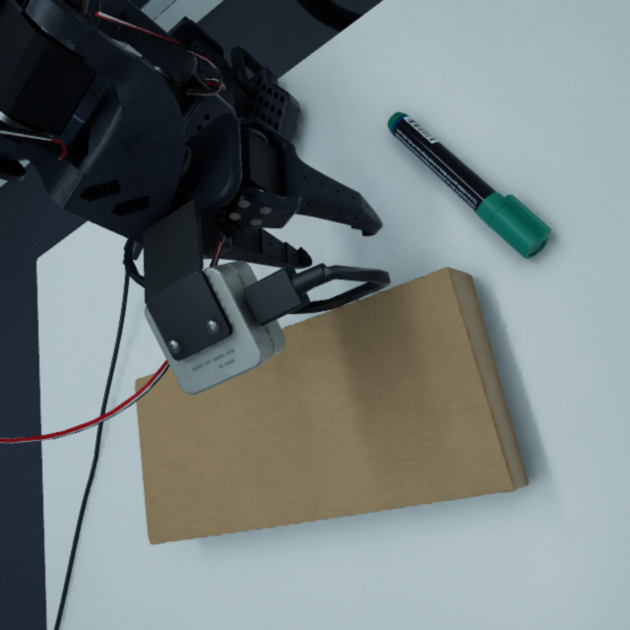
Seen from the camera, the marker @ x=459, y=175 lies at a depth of 30.2 cm.
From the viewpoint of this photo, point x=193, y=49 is 27.4 cm away.
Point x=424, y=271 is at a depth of 32.2 cm.
